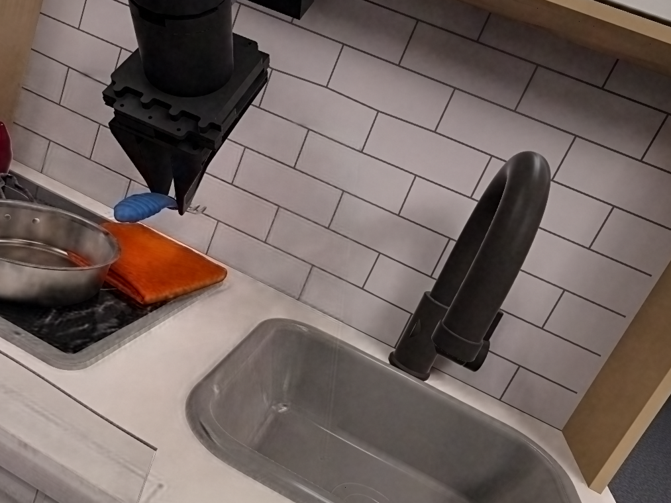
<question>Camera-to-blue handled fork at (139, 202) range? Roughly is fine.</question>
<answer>approx. 31 cm</answer>
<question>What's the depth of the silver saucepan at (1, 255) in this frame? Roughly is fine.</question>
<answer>approx. 30 cm</answer>
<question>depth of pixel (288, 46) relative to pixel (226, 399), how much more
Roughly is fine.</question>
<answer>approx. 13 cm</answer>
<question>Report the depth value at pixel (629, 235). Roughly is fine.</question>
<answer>approx. 39 cm</answer>
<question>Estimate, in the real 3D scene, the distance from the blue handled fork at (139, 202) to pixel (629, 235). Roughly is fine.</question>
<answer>approx. 37 cm</answer>
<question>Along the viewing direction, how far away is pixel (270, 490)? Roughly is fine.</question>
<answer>approx. 23 cm</answer>
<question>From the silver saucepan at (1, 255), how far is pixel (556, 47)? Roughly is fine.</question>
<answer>approx. 42 cm</answer>
